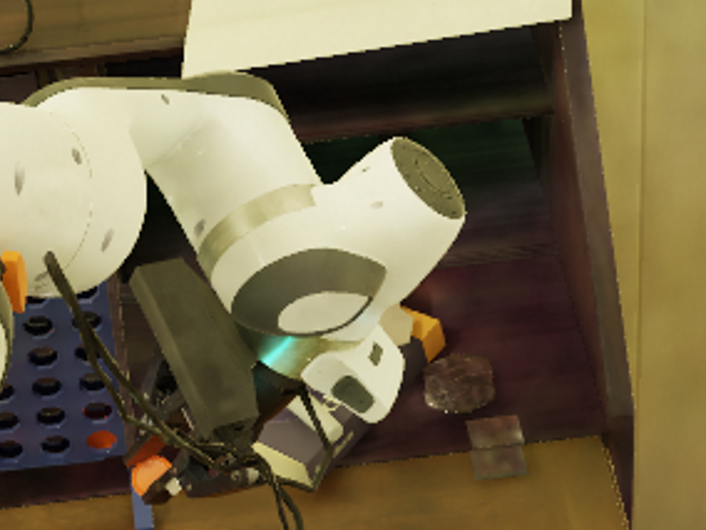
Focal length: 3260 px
Taking depth into account, pixel (533, 180) and pixel (135, 334) are 38 cm apart.
Depth comparison of pixel (135, 334) and pixel (413, 210): the farther is pixel (135, 334).
Taking depth into account, pixel (381, 456) and pixel (607, 13) are 59 cm apart.
Pixel (381, 456) appears at a camera distance of 254 cm.
Between pixel (413, 210) and pixel (234, 419), the distance is 19 cm.
In camera coordinates, pixel (679, 93) has a depth of 302 cm.
The camera sees pixel (234, 419) at a depth of 218 cm.
The camera's distance to pixel (607, 13) comes out to 295 cm.
